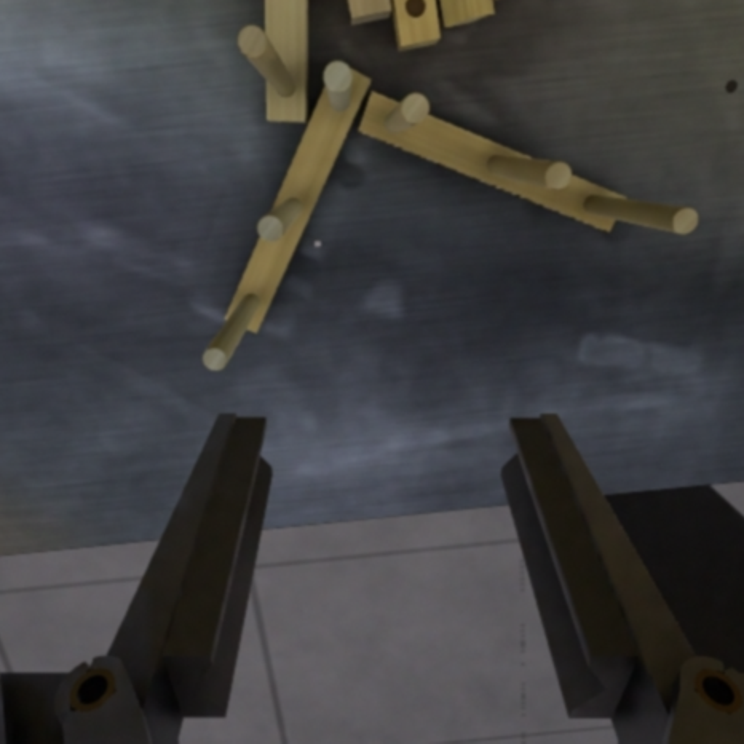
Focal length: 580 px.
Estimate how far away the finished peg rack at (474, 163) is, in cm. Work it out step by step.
Real span ~ 14.9 cm
Edges: (367, 103), (685, 233)
Span in the image = sqrt((685 - 367)**2 + (233 - 103)**2) = 344 px
Distance = focal length * real span / span in the image = 580 * 14.9 / 344 = 25.1 cm
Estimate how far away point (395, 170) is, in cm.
29.2
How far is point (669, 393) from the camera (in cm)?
33.8
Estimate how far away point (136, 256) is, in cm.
30.2
